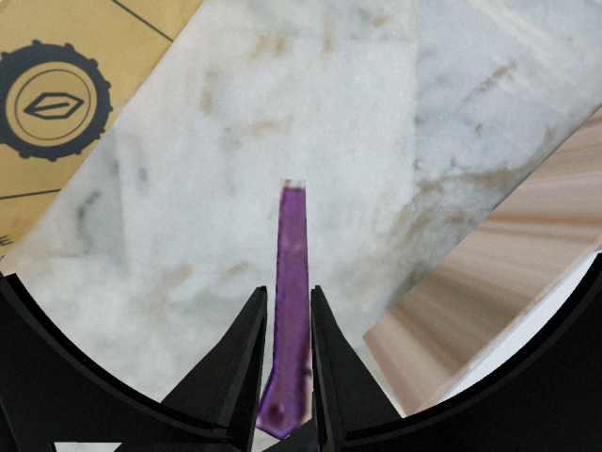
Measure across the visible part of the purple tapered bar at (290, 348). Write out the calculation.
Actual size ≈ 12.3 cm
Endpoints: (281, 440), (305, 199)
Size in the image = √((305 − 281)² + (440 − 199)²) = 242 px
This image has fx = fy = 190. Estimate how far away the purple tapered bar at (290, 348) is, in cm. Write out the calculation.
Depth = focal length × actual size / size in the image = 190 × 12.3 / 242 = 9.7 cm
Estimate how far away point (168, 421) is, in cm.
1.2
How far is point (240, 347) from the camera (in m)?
0.066
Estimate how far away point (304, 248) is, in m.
0.104
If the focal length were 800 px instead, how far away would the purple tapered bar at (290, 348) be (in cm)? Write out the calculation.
Depth = focal length × actual size / size in the image = 800 × 12.3 / 242 = 40.7 cm
